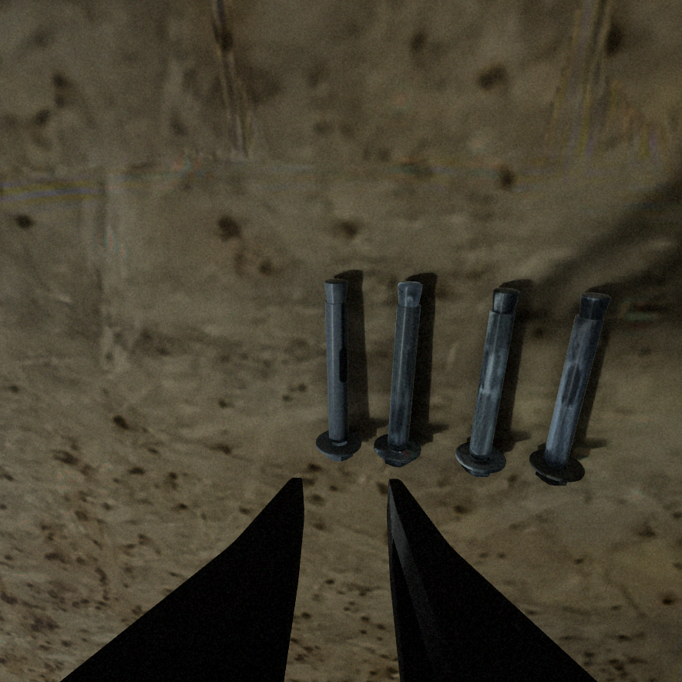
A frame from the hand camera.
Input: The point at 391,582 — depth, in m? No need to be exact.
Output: It's 0.09 meters away.
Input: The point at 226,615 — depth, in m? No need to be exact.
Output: It's 0.05 meters away.
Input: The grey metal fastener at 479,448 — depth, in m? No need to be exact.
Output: It's 0.17 meters away.
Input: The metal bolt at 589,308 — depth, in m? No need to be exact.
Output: It's 0.14 meters away.
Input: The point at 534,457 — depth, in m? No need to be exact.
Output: It's 0.17 meters away.
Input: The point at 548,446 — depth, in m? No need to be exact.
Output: It's 0.17 meters away.
